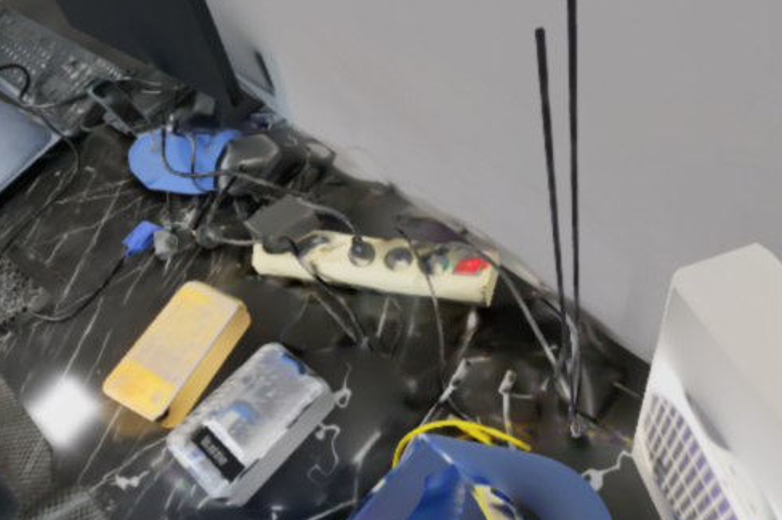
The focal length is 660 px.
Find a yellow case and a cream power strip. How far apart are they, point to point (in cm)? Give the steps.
Yellow case: pixel (164, 351), depth ≈ 79.5 cm
Cream power strip: pixel (337, 258), depth ≈ 82.2 cm
Gap across the image ≈ 23.5 cm
Depth gap = 82.2 - 79.5 = 2.7 cm
Distance = √(gap across the image² + depth gap²) = √(23.5² + 2.7²) = 23.7 cm
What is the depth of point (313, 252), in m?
0.836
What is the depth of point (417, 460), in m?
0.610
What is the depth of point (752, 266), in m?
0.374
